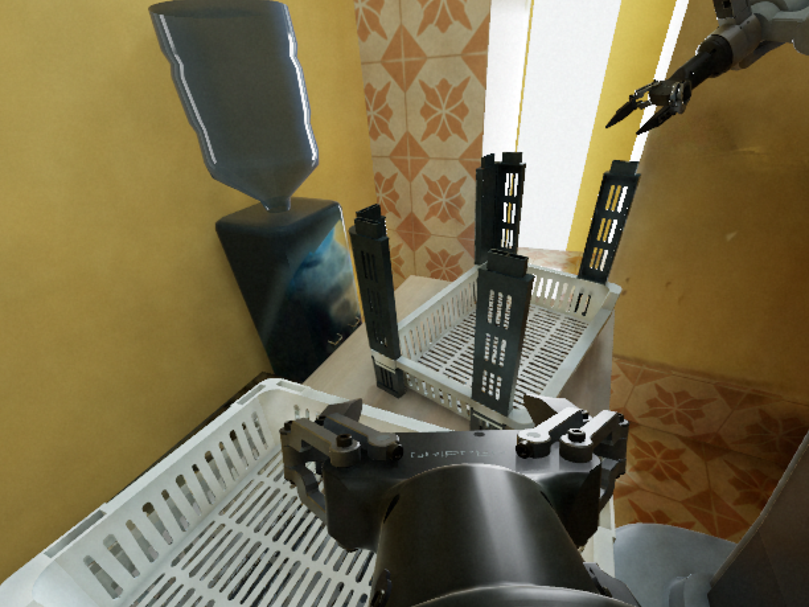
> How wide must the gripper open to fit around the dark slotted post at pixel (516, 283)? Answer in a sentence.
The physical width of the dark slotted post at pixel (516, 283) comes out to 5.7 centimetres.
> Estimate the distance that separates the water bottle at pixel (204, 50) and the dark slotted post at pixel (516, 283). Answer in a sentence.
The distance separating the water bottle at pixel (204, 50) and the dark slotted post at pixel (516, 283) is roughly 74.9 centimetres.
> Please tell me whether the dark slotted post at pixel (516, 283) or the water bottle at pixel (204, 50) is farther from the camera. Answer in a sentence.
Measured from the camera, the farther of the dark slotted post at pixel (516, 283) and the water bottle at pixel (204, 50) is the water bottle.
